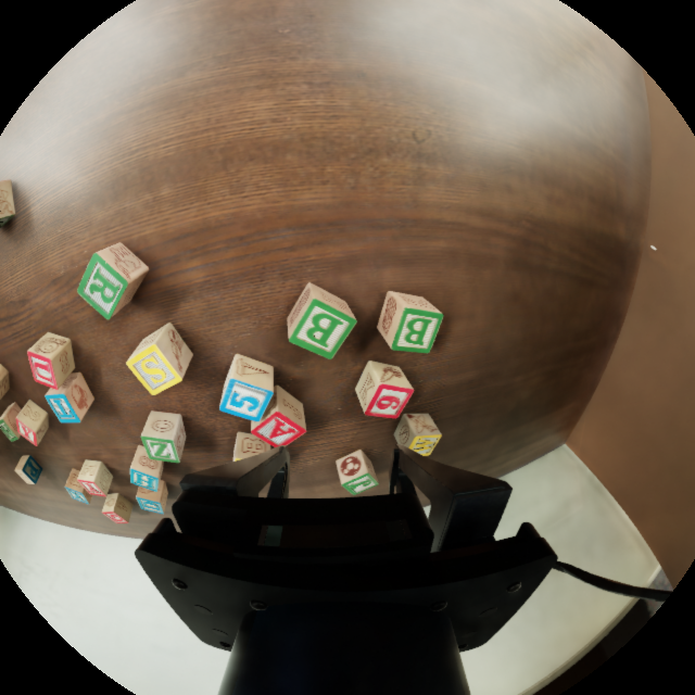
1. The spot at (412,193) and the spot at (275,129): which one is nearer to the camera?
The spot at (275,129) is in front.
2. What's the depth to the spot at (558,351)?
I'd say 0.272 meters.
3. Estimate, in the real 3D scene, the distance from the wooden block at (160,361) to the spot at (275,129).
The distance is about 0.151 meters.
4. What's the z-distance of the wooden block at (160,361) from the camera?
I'd estimate 0.144 meters.
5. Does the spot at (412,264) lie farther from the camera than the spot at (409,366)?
no
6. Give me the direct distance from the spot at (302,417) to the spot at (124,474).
Approximately 0.239 meters.
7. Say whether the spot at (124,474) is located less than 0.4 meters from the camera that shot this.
yes
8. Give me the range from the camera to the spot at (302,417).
I'd estimate 0.204 meters.
